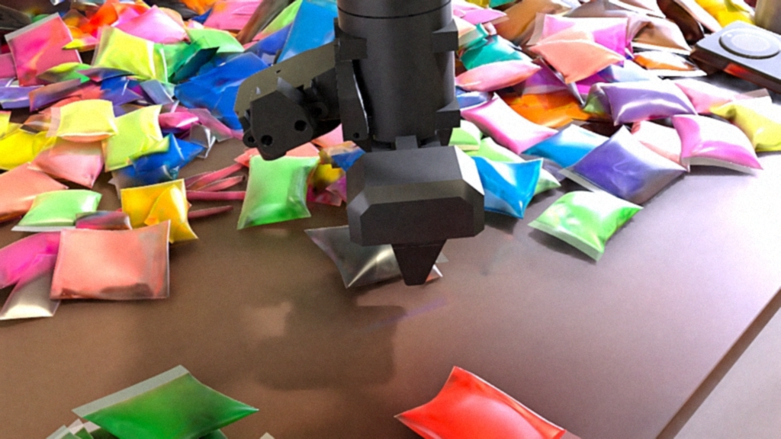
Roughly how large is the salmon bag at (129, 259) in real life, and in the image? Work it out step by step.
Real size ≈ 6.7 cm
Edges: (57, 258), (168, 260)
Size in pixels = √((168 − 57)² + (260 − 258)²) = 111 px
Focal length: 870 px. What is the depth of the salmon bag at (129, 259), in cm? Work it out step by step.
Distance = focal length × real size ÷ size in pixels = 870 × 6.7 ÷ 111 = 52.5 cm
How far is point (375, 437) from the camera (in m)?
0.42
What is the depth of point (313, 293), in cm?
52.5
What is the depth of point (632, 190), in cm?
58.5
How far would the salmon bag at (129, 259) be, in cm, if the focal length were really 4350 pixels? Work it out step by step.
Distance = focal length × real size ÷ size in pixels = 4350 × 6.7 ÷ 111 = 262.6 cm
